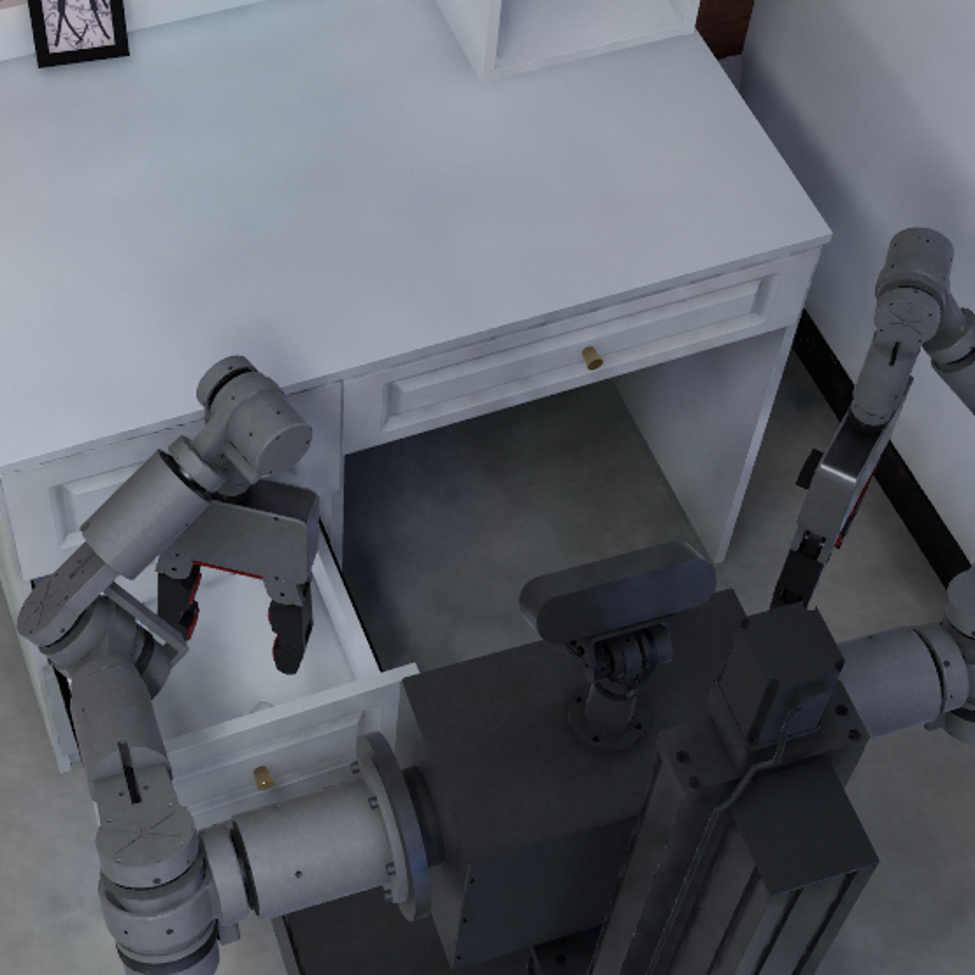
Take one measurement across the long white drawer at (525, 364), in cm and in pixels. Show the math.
Physical span ~ 59.6 cm
Edges: (340, 417), (808, 284)
Apparent span = sqrt((808 - 340)**2 + (417 - 284)**2) = 487 px
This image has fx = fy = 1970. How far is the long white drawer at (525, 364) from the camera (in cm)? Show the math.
Depth = focal length * physical span / apparent span = 1970 * 59.6 / 487 = 241.1 cm
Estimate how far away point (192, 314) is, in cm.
219.4
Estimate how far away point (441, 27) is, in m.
2.49
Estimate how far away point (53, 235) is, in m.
2.25
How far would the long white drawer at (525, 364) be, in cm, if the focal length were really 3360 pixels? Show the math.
Depth = focal length * physical span / apparent span = 3360 * 59.6 / 487 = 411.2 cm
